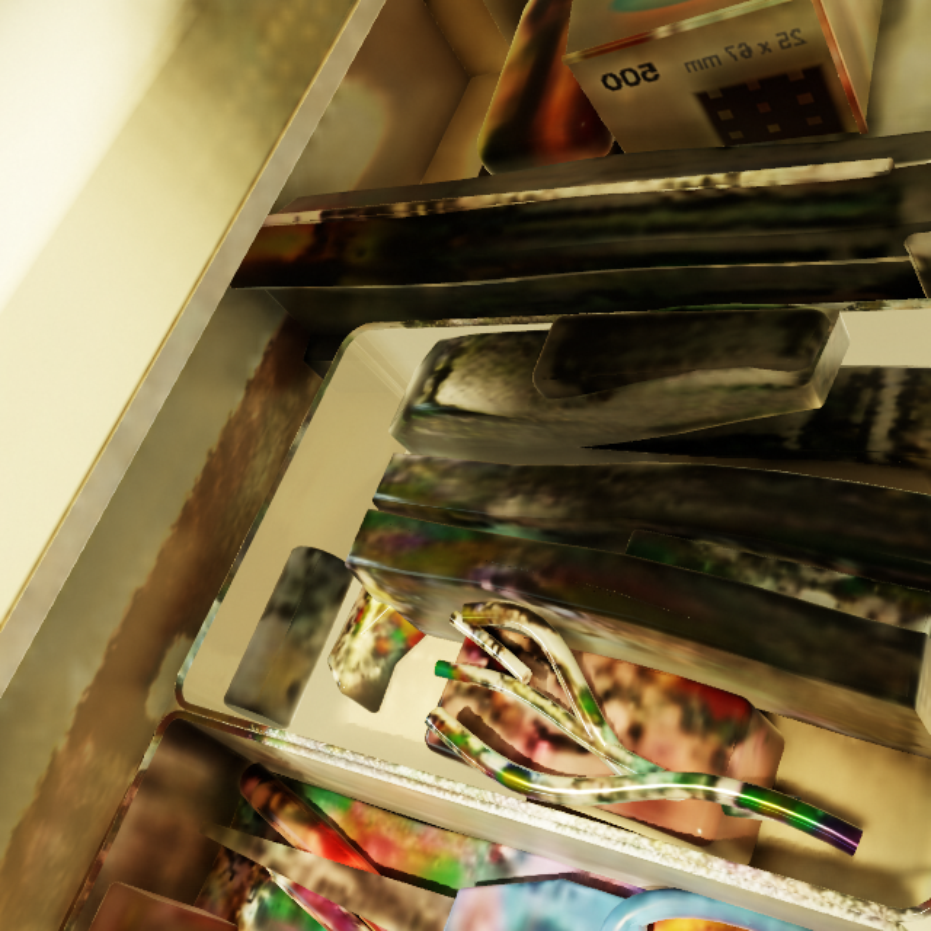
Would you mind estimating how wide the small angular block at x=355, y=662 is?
approx. 2.3 cm
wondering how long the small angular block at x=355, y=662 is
approx. 3.2 cm
